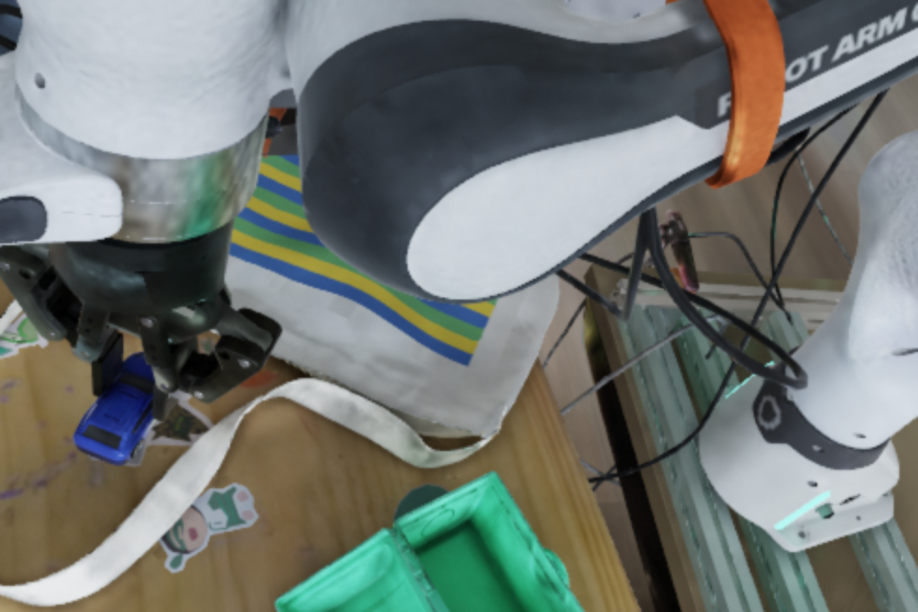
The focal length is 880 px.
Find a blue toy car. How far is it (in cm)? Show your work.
Pixel: (133, 407)
Endpoints: (99, 394), (153, 424)
Size in the image = √((153 − 99)² + (424 − 394)²) = 62 px
True size ≈ 3.2 cm
Distance = focal length × true size / size in the image = 880 × 3.2 / 62 = 45.4 cm
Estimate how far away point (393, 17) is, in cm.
24.5
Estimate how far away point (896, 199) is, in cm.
68.6
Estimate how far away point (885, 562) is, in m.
0.903
